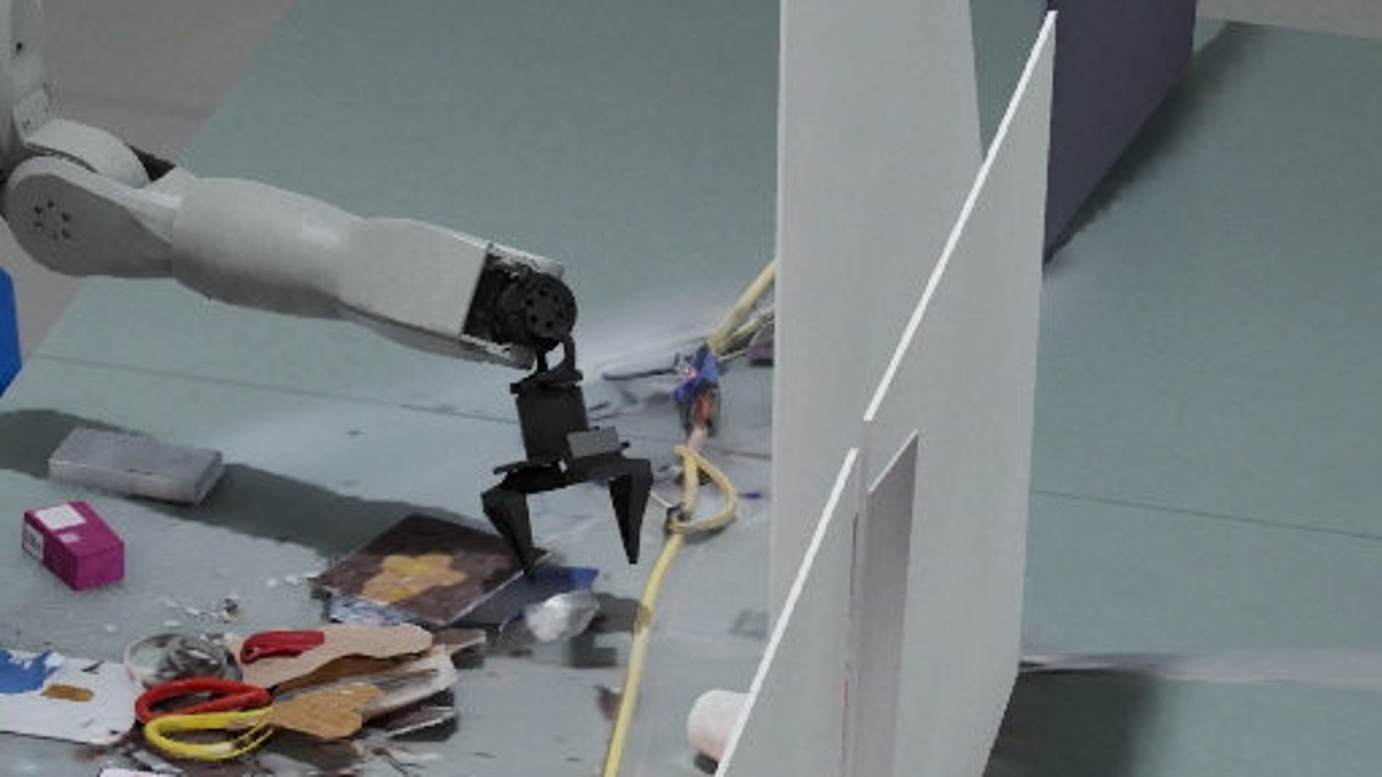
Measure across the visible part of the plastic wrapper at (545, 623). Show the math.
Real span ~ 9.1 cm
Opposite edges: (497, 638), (598, 607)
Span in the image = sqrt((598 - 497)**2 + (638 - 607)**2) = 106 px
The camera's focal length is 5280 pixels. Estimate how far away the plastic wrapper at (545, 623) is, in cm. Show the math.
Distance = focal length * real span / span in the image = 5280 * 9.1 / 106 = 453.3 cm
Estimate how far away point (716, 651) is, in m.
4.469
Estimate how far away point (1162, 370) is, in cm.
500.1
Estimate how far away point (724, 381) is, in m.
4.920
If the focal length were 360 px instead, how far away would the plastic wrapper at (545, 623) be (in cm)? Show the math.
Distance = focal length * real span / span in the image = 360 * 9.1 / 106 = 30.9 cm
